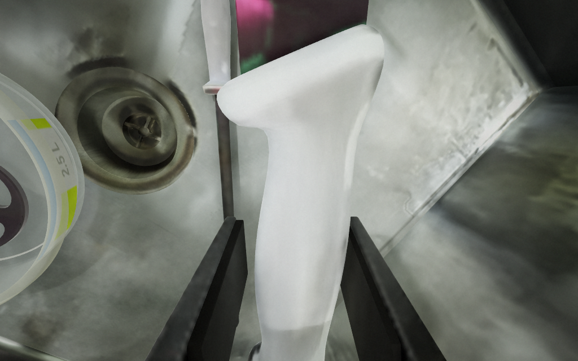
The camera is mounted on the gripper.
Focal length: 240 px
Prompt: What do the fingertips have to move, sideways, up/down and forward/back, to reach the honing steel @ (217, 30)?
Response: left by 0.059 metres, up by 0.105 metres, forward by 0.142 metres

Prompt: Which ways, and how much each, should the gripper shift so its fingertips land on the drain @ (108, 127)?
Response: left by 0.194 metres, up by 0.020 metres, forward by 0.177 metres

Prompt: What's the remaining forward stroke to the dark wheel plate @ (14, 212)?
Response: about 0.111 metres

Prompt: Determine the left-right offset of the dark wheel plate from the fingertips.
Response: left by 0.255 metres

